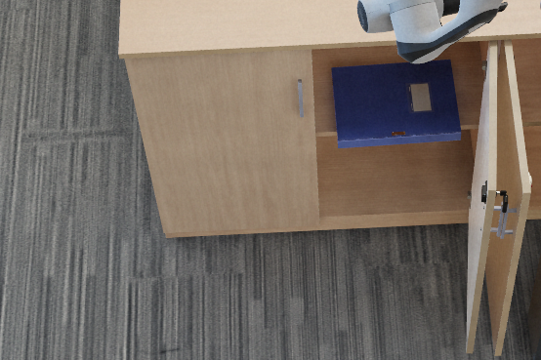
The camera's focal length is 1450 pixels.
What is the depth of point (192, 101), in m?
3.56
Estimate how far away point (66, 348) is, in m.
3.96
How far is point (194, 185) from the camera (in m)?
3.88
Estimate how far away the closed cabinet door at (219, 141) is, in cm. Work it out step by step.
True span ≈ 44.0 cm
Endpoints: (143, 145), (315, 137)
Apparent span = √((315 - 143)² + (145 - 137)²) = 172 px
Distance from the camera = focal length · true span / apparent span = 1450 · 44.0 / 172 = 370.9 cm
